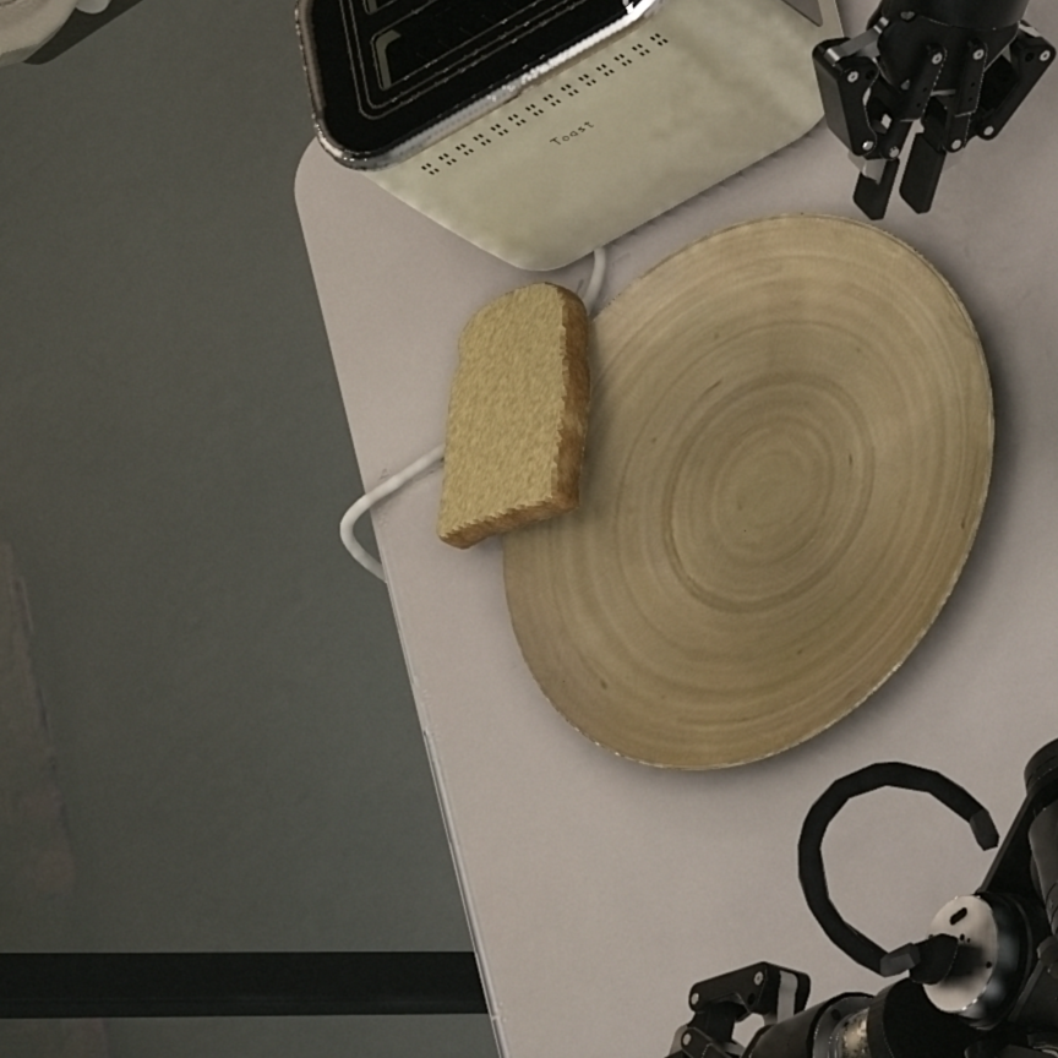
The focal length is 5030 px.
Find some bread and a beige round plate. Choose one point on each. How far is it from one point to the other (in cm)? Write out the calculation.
Bread: pixel (522, 393), depth ≈ 267.9 cm
Beige round plate: pixel (828, 356), depth ≈ 261.2 cm
Difference across the image ≈ 16.3 cm
Depth difference = 267.9 − 261.2 = 6.7 cm
Total distance = √(difference across the image² + depth difference²) = √(16.3² + 6.7²) = 17.6 cm
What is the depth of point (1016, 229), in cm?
258.4
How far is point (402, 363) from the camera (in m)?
2.798
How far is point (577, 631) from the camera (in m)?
2.637
